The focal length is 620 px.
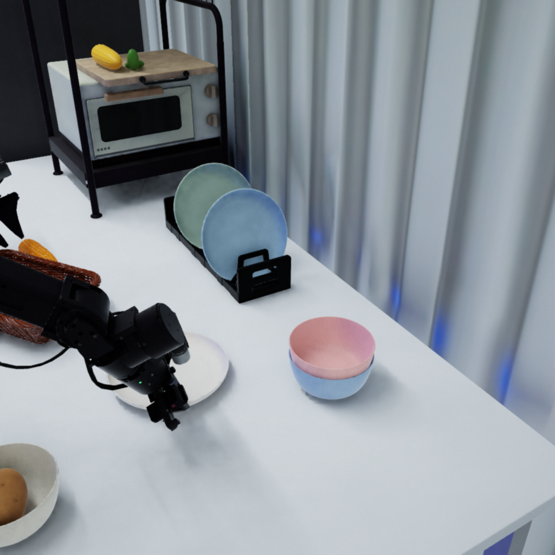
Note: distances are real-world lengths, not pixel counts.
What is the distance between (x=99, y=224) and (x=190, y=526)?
967mm

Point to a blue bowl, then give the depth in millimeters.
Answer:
[336,393], 991 millimeters

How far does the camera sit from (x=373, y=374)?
1.080m

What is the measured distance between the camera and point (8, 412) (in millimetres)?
999

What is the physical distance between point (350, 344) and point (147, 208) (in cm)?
82.2

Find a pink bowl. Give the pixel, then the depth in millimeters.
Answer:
(346, 344), 1084 millimeters

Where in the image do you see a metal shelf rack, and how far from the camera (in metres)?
(152, 166), 1.652 metres

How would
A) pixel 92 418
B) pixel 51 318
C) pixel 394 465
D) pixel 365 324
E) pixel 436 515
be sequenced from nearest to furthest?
pixel 51 318 → pixel 436 515 → pixel 394 465 → pixel 92 418 → pixel 365 324

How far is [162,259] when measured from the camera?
4.707 feet

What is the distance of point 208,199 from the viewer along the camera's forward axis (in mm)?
1426

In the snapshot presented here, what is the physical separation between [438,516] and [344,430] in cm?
19.3

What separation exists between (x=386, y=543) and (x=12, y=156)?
1.719m

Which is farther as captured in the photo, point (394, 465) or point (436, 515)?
point (394, 465)

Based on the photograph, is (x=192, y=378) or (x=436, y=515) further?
(x=192, y=378)

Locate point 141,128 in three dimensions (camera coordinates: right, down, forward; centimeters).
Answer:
(-35.1, -38.4, 160.6)

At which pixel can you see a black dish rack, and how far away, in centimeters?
[246,292], 126.7 centimeters

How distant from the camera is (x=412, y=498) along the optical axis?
2.799 feet

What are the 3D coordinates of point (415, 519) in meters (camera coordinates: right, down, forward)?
(0.182, 0.320, 0.824)

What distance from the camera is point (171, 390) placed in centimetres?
88.0

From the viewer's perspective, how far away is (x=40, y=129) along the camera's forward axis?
2008 millimetres

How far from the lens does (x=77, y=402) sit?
40.09 inches

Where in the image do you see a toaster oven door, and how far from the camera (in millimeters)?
(108, 125), 1556 millimeters
